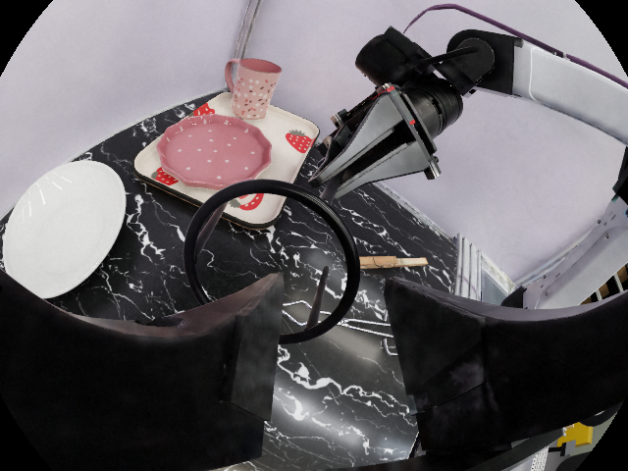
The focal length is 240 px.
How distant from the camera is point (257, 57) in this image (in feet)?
1.701

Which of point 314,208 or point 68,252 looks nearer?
point 314,208

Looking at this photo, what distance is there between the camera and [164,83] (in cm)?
40.2

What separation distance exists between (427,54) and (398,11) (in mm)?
321

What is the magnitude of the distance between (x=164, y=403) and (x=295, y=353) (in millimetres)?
267

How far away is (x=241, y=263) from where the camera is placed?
297 mm

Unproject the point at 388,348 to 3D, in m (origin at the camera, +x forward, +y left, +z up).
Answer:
(0.303, -0.104, -0.159)

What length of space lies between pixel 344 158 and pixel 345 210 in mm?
295

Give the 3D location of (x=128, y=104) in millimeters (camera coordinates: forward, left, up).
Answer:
(351, 391, 276)

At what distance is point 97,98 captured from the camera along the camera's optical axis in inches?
10.69

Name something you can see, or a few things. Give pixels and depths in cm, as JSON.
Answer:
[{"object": "black tripod stand", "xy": [323, 205], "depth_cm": 9.1}, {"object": "white round plate", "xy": [72, 223], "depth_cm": 21.2}, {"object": "wooden clamp", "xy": [374, 261], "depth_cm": 35.9}, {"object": "pink mug", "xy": [249, 78], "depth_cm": 38.6}, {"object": "pink round plate", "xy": [216, 142], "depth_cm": 38.4}]

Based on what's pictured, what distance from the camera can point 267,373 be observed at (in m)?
0.070

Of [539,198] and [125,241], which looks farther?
[539,198]

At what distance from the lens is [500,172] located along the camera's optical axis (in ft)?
1.394

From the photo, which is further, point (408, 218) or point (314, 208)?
point (408, 218)

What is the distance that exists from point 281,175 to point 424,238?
0.314 m

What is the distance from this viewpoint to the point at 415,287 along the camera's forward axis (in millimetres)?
82

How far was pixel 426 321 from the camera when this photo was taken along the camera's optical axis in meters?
0.068
